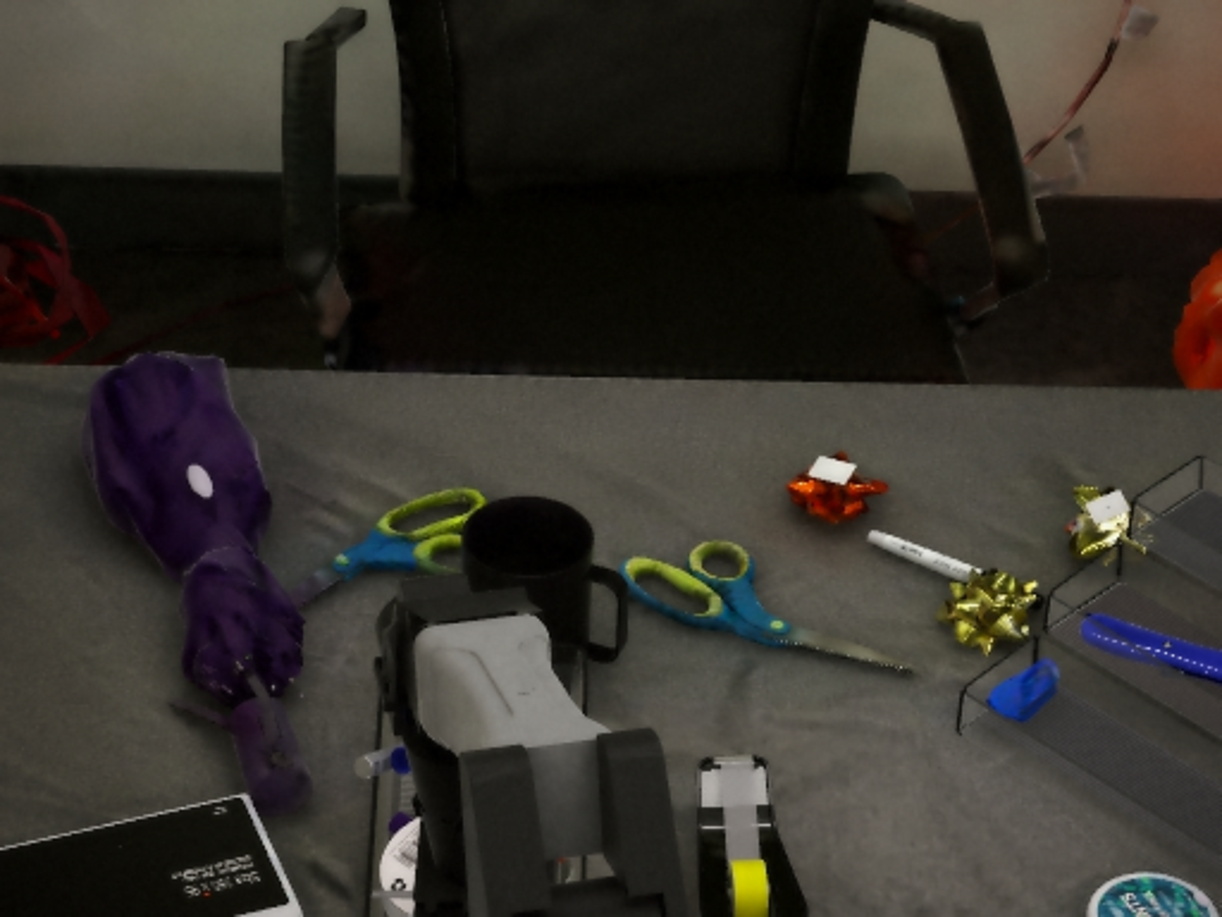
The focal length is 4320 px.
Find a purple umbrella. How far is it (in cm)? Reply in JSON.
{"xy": [158, 409], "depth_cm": 282.5}
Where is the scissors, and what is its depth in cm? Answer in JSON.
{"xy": [750, 622], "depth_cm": 277.9}
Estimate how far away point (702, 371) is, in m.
3.45
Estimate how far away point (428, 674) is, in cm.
210.4
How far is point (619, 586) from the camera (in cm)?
267.9
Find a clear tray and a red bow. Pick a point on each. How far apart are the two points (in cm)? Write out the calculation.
Clear tray: pixel (1180, 801), depth ≈ 265.3 cm
Red bow: pixel (838, 483), depth ≈ 286.4 cm
Offset across the image ≈ 27.7 cm
Depth offset = 286.4 − 265.3 = 21.1 cm
Total distance = √(offset across the image² + depth offset²) = √(27.7² + 21.1²) = 34.8 cm
